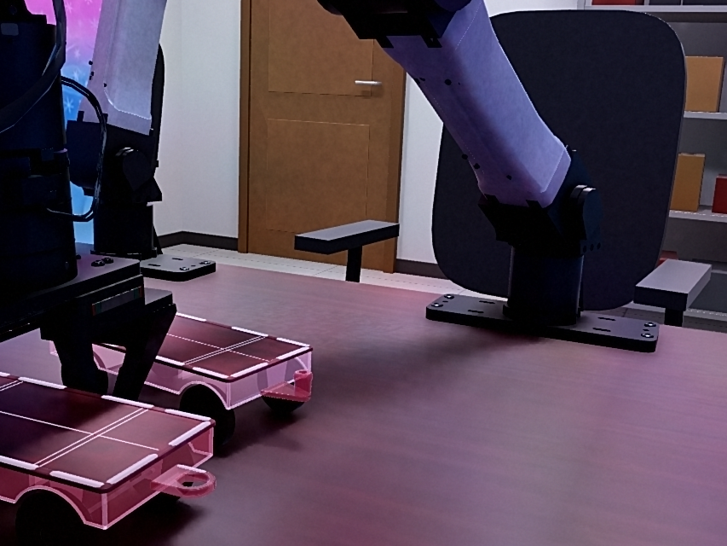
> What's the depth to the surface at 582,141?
~58.4 inches
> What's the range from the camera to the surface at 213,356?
~17.9 inches
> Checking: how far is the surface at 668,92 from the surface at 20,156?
~51.8 inches
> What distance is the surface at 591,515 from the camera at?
~15.1 inches
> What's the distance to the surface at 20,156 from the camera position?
~12.3 inches
